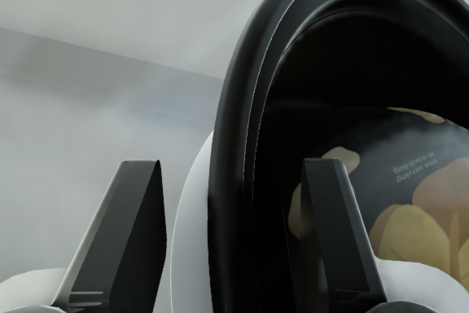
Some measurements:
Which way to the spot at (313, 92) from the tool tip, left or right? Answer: right
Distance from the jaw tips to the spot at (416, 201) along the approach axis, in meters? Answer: 0.016 meters
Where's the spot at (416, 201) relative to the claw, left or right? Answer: right
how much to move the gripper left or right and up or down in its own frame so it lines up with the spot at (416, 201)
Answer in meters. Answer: right: 0.039 meters, down: 0.011 meters
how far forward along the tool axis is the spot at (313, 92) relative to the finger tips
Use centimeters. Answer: 9.5 centimeters
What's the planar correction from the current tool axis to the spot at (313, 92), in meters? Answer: right: 0.024 meters, down: 0.018 meters
